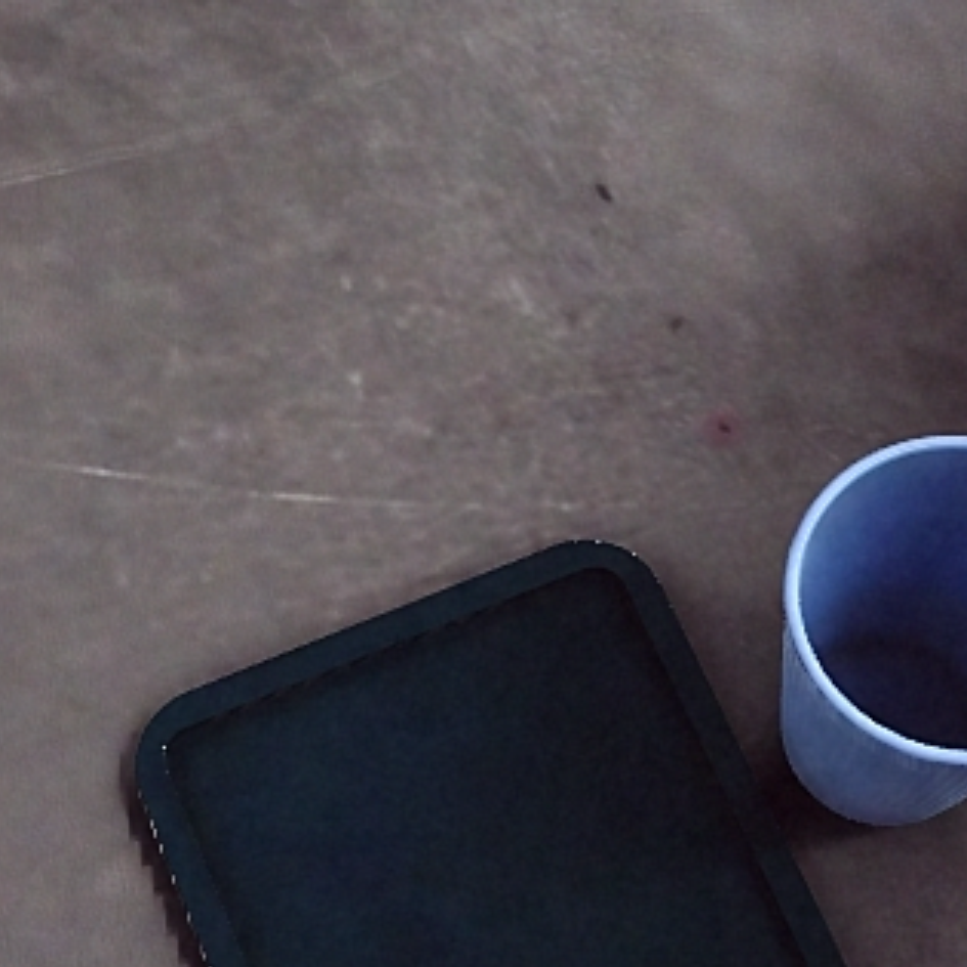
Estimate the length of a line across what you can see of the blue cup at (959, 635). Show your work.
Physical span ≈ 9.2 cm
Opposite edges: (959, 435), (959, 801)
Apparent span = 801 - 435 = 366 px
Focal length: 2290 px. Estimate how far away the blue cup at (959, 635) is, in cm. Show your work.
Distance = focal length · physical span / apparent span = 2290 · 9.2 / 366 = 57.6 cm
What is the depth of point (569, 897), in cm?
63.6
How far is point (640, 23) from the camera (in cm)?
72.2
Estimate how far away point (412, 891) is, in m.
0.639
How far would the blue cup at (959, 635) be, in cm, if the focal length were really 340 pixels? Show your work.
Distance = focal length · physical span / apparent span = 340 · 9.2 / 366 = 8.5 cm
